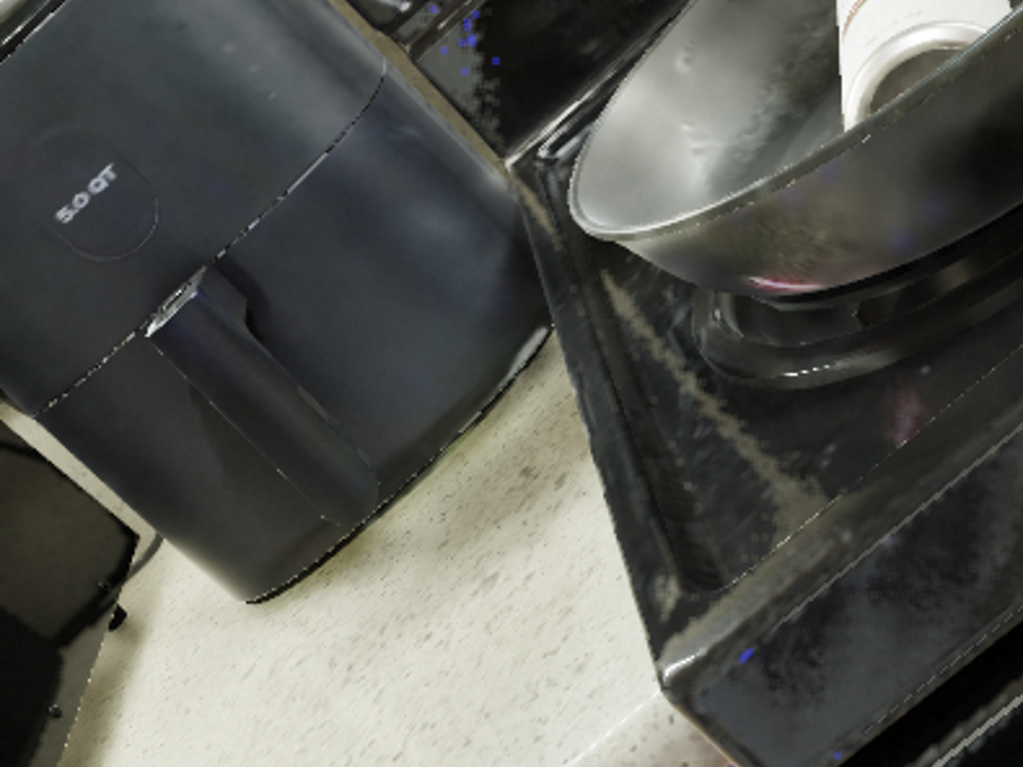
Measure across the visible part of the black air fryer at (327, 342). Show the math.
Actual size ≈ 25.5 cm
Edges: (145, 522), (494, 180)
Apparent size = sqrt((494 - 145)^2 + (522 - 180)^2) = 489 px
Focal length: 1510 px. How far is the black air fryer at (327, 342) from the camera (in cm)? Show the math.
Distance from the camera = focal length * actual size / apparent size = 1510 * 25.5 / 489 = 78.7 cm
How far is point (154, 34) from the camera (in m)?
0.70
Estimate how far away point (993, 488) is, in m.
0.36
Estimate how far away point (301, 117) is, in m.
0.73
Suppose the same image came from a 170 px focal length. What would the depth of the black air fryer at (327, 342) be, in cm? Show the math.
Distance from the camera = focal length * actual size / apparent size = 170 * 25.5 / 489 = 8.9 cm
